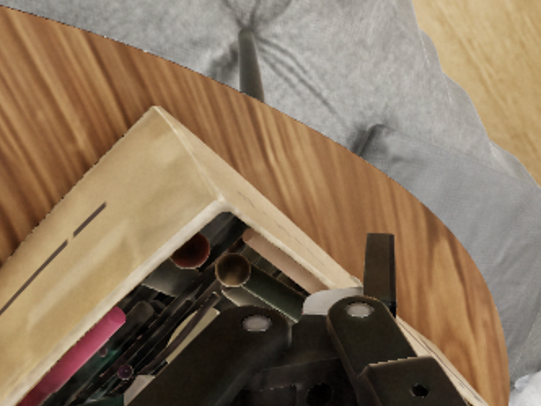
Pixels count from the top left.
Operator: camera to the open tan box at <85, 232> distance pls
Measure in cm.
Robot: It's 23.7 cm away.
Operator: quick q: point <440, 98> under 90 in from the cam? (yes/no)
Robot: yes
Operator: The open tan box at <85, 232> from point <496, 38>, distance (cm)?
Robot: Straight line: 137.8 cm.
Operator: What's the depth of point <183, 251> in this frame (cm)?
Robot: The depth is 22.2 cm.
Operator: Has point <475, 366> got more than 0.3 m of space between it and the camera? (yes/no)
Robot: yes
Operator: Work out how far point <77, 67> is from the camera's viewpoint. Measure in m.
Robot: That's 0.267 m.
